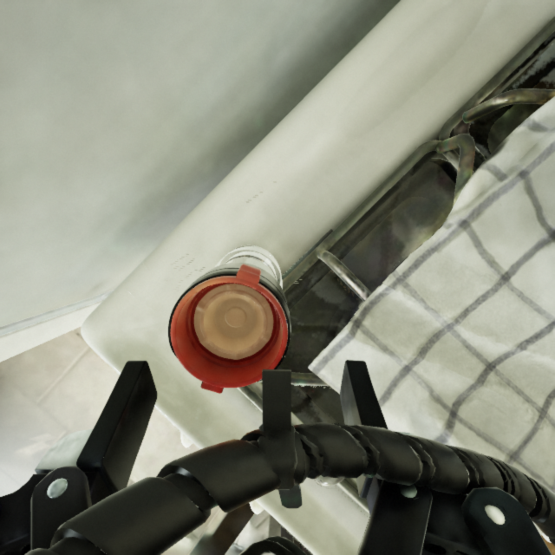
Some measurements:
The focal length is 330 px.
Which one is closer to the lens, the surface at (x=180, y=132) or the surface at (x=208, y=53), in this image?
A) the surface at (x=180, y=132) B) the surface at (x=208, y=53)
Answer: B)
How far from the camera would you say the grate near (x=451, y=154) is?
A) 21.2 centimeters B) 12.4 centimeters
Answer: A)
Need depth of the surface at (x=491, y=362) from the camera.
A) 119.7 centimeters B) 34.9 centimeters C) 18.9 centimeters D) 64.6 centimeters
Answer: C)
